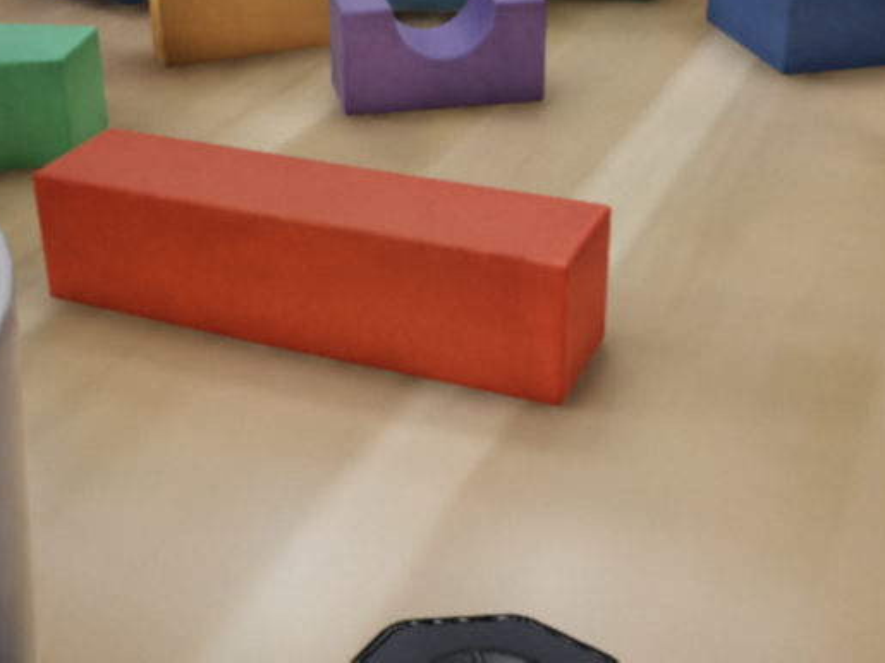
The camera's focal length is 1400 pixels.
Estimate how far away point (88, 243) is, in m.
0.374
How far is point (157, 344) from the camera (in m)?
0.366
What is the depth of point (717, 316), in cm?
37.6
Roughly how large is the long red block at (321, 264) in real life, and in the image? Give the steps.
True size: about 15.3 cm
Endpoints: (39, 220), (606, 309)
Size in pixels = sqrt((606 - 39)^2 + (309 - 220)^2) = 574 px
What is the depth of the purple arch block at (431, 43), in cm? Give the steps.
True size: about 8.0 cm
Endpoints: (330, 50), (546, 37)
Size in pixels = sqrt((546 - 330)^2 + (50 - 37)^2) = 216 px
Distance from the camera = focal length * true size / size in pixels = 1400 * 8.0 / 216 = 51.9 cm
